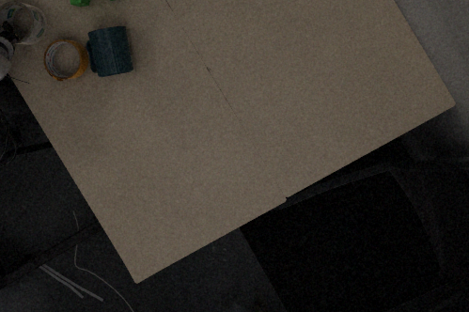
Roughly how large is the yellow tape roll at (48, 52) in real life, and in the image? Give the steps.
Actual size ≈ 9.5 cm
Edges: (43, 60), (88, 60)
Apparent size = 88 - 43 = 45 px
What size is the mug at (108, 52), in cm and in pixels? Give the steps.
Actual size ≈ 9.7 cm
Edges: (104, 28), (113, 75)
Apparent size = sqrt((113 - 104)^2 + (75 - 28)^2) = 48 px
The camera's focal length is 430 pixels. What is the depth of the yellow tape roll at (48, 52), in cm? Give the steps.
Depth = focal length * actual size / apparent size = 430 * 9.5 / 45 = 90.8 cm
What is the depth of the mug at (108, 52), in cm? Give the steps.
Depth = focal length * actual size / apparent size = 430 * 9.7 / 48 = 86.9 cm
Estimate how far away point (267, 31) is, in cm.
91.9
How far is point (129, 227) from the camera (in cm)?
98.9
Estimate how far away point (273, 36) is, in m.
0.918
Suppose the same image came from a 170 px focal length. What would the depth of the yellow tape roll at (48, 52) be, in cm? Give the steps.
Depth = focal length * actual size / apparent size = 170 * 9.5 / 45 = 35.9 cm
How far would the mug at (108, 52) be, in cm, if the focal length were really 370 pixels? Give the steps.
Depth = focal length * actual size / apparent size = 370 * 9.7 / 48 = 74.8 cm
